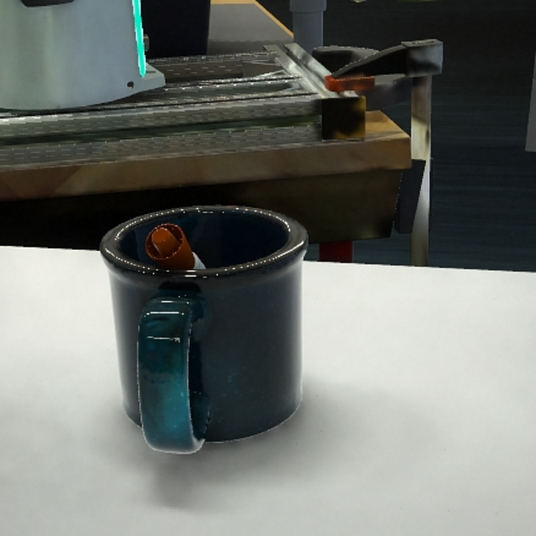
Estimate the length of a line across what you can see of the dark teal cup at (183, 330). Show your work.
Physical size ≈ 9.3 cm
Edges: (116, 340), (302, 313)
Size in pixels = √((302 − 116)² + (340 − 313)²) = 188 px
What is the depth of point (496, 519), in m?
0.43
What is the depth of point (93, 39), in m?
0.85
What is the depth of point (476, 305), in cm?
63.6
